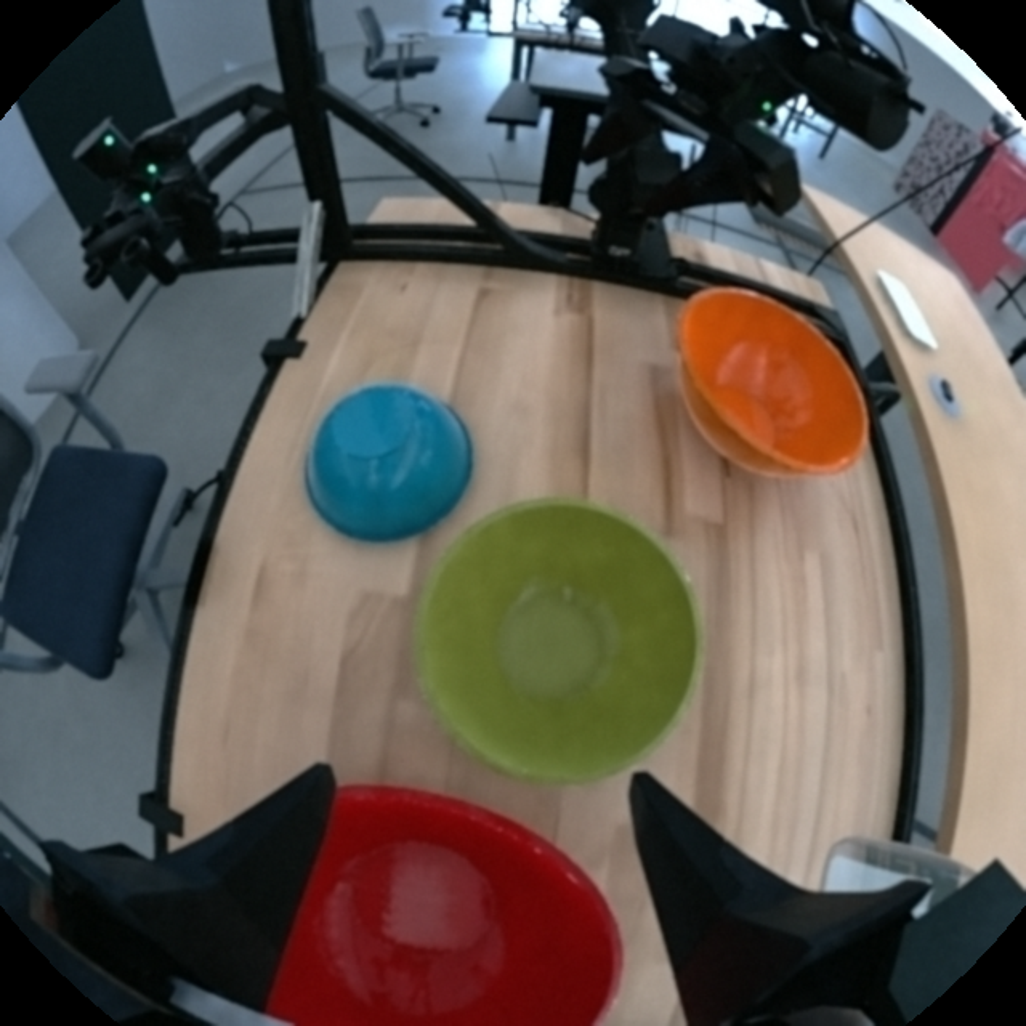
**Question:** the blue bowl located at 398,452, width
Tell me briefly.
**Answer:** Best guess: 137 mm.

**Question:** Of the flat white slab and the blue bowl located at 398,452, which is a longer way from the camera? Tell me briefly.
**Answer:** The flat white slab is deeper.

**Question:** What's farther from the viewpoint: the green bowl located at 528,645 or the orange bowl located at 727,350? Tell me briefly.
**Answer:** It's the orange bowl.

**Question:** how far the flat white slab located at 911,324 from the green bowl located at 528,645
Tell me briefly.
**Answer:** My estimate is 796 mm.

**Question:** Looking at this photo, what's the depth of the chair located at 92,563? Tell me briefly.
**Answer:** I'd estimate 614 mm.

